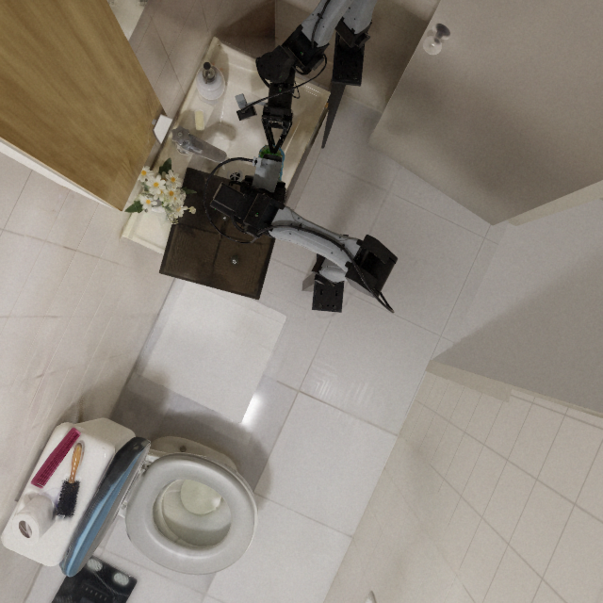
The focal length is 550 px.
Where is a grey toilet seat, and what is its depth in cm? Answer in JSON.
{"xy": [228, 486], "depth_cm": 190.1}
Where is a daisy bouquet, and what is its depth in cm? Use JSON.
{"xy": [164, 193], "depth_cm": 131.9}
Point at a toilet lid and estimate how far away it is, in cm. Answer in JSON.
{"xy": [95, 518], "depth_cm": 146.3}
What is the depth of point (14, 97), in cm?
54.0
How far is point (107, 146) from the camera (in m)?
0.820
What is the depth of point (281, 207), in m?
1.079
